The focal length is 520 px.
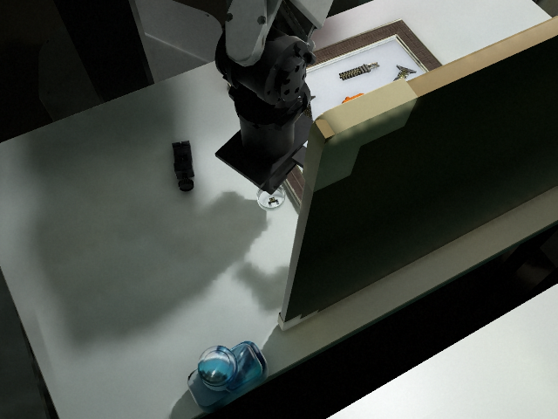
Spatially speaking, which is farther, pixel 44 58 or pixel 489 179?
pixel 44 58

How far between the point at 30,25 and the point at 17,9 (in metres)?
0.119

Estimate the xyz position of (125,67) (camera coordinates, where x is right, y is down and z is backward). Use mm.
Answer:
(-307, -284, -1037)

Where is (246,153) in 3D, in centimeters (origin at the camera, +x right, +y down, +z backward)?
(-3.5, -6.1, -56.0)

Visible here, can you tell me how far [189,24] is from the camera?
4.356ft

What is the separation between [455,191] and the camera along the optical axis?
1.381 ft

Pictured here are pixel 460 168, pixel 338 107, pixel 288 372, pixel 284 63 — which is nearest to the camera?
pixel 338 107

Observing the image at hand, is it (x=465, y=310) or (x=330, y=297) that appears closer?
(x=330, y=297)

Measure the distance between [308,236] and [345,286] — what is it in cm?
24.3

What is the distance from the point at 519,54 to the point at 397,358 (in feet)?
3.860

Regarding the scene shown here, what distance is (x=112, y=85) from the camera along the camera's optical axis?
106.7cm

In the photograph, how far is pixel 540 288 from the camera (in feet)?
4.588

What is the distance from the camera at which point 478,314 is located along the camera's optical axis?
1365 millimetres

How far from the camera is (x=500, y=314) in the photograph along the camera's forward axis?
136.4 centimetres

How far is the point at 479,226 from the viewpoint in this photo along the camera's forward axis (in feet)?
2.159

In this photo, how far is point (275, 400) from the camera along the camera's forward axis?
4.154 ft

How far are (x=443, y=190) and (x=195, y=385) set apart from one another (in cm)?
31.5
